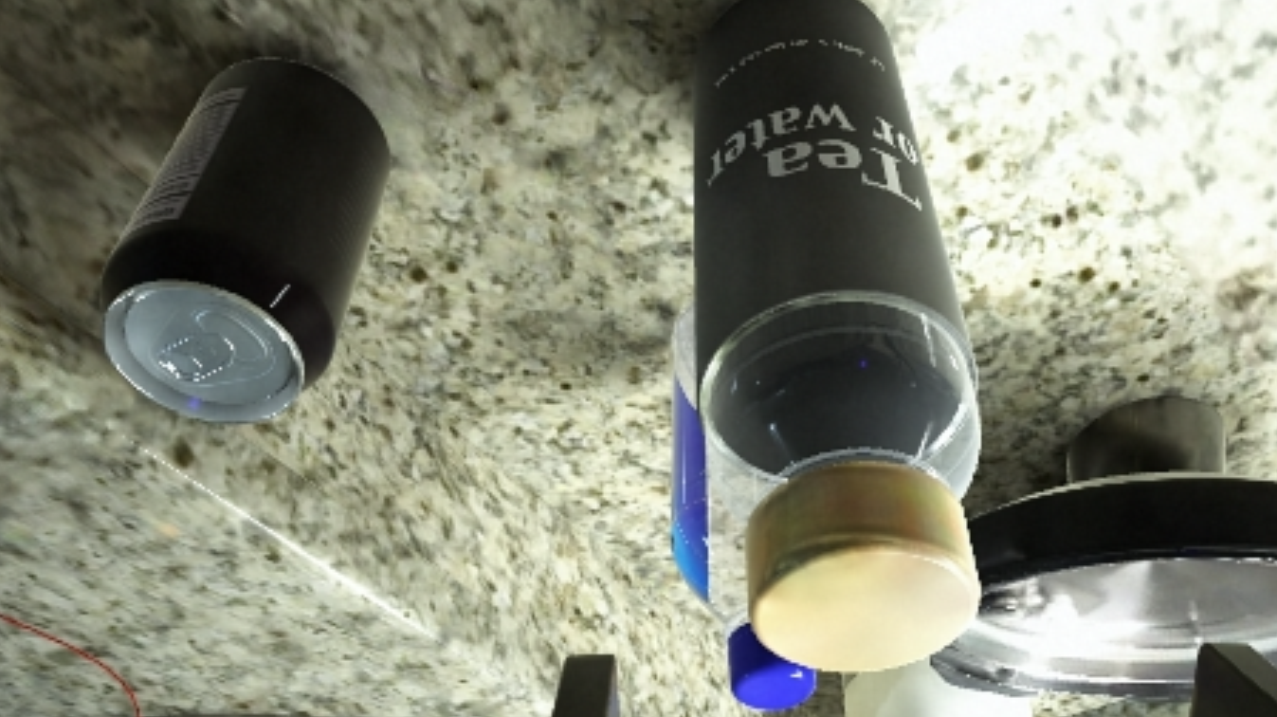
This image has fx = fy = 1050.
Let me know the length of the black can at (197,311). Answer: 12.5 centimetres
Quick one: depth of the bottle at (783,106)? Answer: 29.4 centimetres
